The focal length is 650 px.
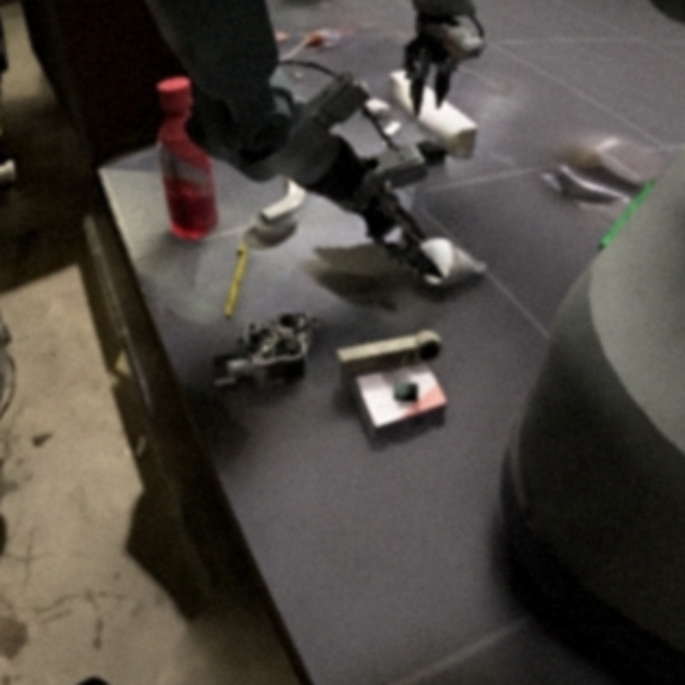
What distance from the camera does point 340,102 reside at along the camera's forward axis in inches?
23.20

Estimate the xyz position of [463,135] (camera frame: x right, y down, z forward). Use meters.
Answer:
(0.197, -0.342, 1.012)

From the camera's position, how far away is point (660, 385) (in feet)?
1.104

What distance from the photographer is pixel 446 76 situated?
0.926 metres

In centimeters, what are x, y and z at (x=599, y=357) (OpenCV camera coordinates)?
(15.5, 0.7, 36.7)

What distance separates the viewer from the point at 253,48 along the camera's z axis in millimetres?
463

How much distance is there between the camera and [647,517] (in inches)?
13.09

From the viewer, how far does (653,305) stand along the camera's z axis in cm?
37.3

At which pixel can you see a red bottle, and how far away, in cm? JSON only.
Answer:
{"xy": [197, 215], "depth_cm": 82.9}

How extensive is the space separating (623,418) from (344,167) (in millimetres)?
394

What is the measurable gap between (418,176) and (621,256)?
0.285 m

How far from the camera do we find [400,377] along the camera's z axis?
2.119 feet

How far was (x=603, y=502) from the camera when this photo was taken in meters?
0.361
